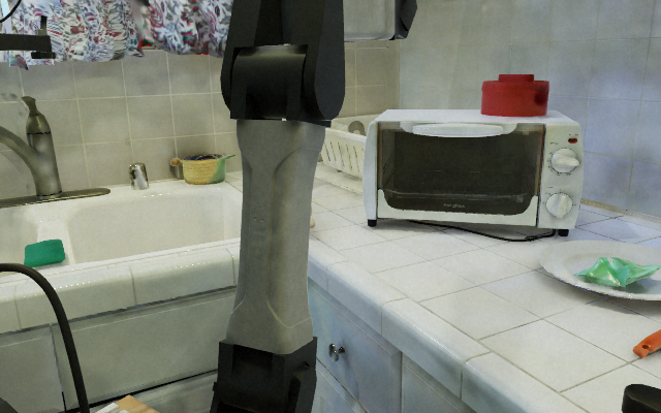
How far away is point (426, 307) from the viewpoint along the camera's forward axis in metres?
0.677

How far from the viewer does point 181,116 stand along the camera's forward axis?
4.571 ft

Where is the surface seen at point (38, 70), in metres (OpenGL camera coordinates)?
(-0.677, 0.315, -1.225)

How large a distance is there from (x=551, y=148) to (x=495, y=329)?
391 mm

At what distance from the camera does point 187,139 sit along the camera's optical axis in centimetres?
141.5

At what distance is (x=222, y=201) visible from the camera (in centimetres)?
132.5

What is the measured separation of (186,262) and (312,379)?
44.1cm

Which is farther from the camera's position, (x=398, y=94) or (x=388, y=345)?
(x=398, y=94)

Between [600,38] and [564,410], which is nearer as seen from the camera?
[564,410]

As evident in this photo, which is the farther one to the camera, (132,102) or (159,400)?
(132,102)

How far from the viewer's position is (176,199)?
1.322 metres

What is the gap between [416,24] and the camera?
5.088 ft

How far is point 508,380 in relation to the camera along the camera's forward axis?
518 mm

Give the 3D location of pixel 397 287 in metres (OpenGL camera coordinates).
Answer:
(0.093, -0.113, -0.736)

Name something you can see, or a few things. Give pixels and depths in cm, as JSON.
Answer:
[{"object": "teal sponge", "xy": [43, 248], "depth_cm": 94.4}, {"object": "green packet", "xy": [618, 269], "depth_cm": 70.5}, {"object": "red round container", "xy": [501, 91], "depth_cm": 94.8}, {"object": "white toaster oven", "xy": [431, 181], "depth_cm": 93.5}]

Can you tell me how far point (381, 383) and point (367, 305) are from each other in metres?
0.116

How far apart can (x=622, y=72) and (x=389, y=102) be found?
76.2 cm

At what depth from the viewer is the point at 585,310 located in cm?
65.8
